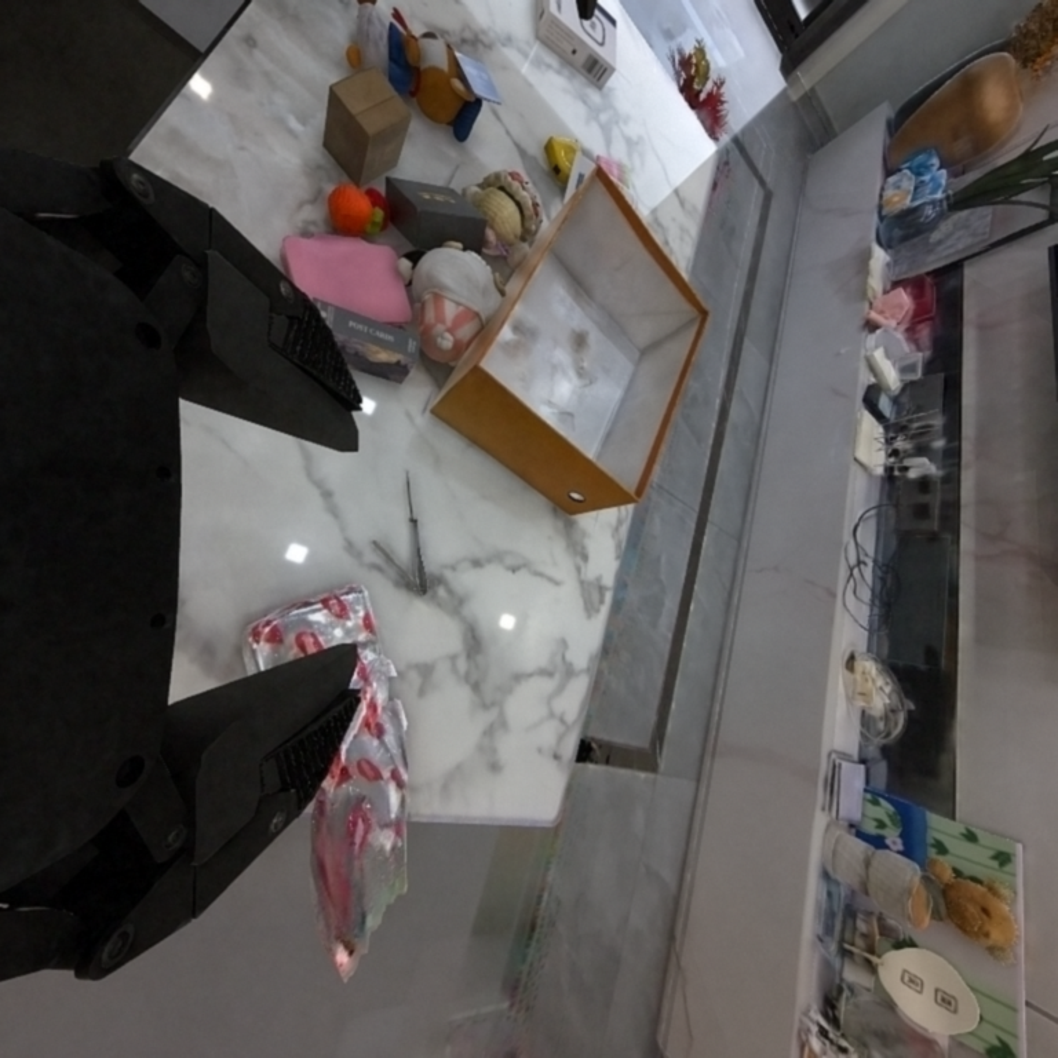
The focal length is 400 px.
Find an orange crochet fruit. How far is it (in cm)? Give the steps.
Position in the image: (353, 221)
Opposite edges: (329, 210), (389, 210)
Apparent span = 389 - 329 = 60 px
True span: about 5.4 cm
Distance from the camera = focal length * true span / apparent span = 400 * 5.4 / 60 = 36.0 cm
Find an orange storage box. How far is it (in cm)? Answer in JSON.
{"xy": [604, 371], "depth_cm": 55.4}
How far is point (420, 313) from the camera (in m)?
0.38
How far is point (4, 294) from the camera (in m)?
0.05
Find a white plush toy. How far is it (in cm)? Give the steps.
Position in the image: (469, 288)
Opposite edges: (414, 314), (503, 286)
Apparent span = sqrt((503 - 414)^2 + (314 - 286)^2) = 93 px
True span: about 9.4 cm
Distance from the camera = focal length * true span / apparent span = 400 * 9.4 / 93 = 40.4 cm
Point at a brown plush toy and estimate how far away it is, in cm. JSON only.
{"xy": [408, 64], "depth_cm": 39.0}
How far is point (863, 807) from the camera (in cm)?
106.8
